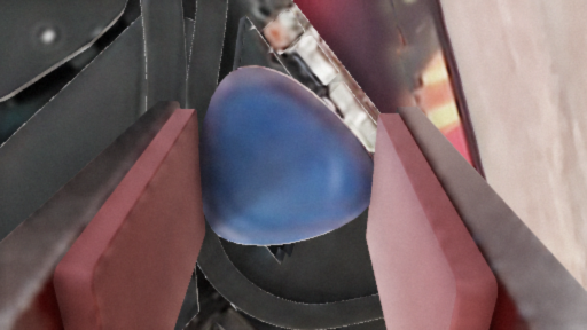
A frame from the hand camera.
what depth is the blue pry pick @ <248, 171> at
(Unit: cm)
About 7.7 centimetres.
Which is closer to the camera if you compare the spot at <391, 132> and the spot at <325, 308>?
The spot at <391, 132>.
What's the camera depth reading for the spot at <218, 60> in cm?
About 13.4 centimetres.
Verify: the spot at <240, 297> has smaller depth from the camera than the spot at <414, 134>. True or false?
False.
